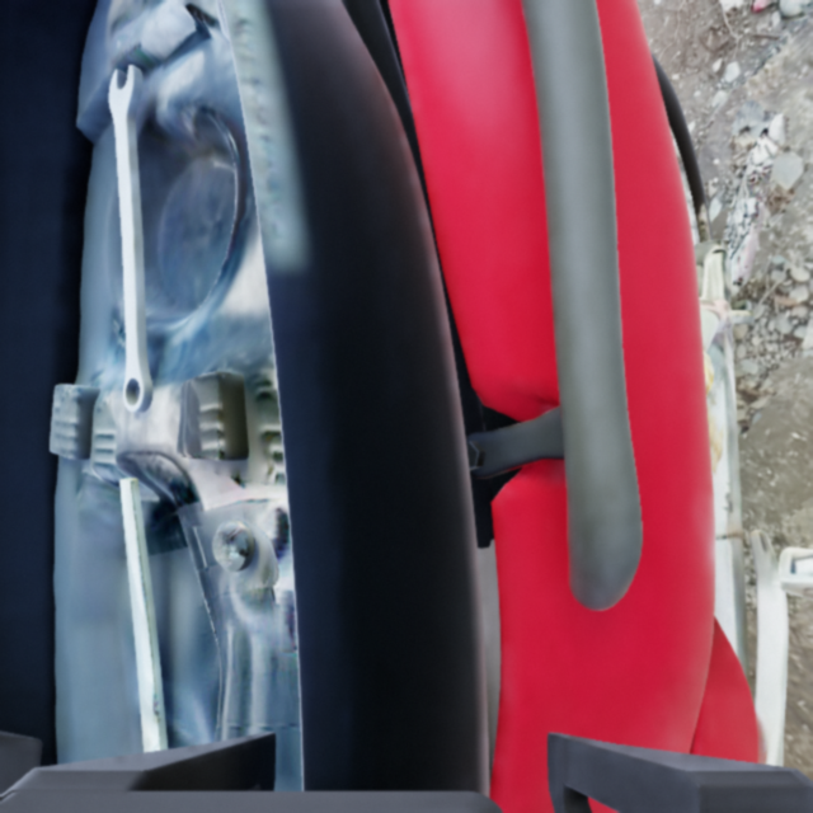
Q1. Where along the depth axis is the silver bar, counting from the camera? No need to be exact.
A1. Its depth is about 9 inches.

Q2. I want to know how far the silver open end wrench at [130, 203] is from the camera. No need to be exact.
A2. That's 9 inches.

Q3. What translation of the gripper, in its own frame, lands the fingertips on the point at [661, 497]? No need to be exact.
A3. Move 4 inches to the right, 2 inches up and 3 inches forward.

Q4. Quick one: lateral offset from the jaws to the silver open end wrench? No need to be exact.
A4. Approximately 4 inches to the left.

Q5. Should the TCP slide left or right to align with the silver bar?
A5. Left, that's it.

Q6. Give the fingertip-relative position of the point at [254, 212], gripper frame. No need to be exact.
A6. 2 inches to the left, 6 inches up and 1 inch forward from the fingertips.

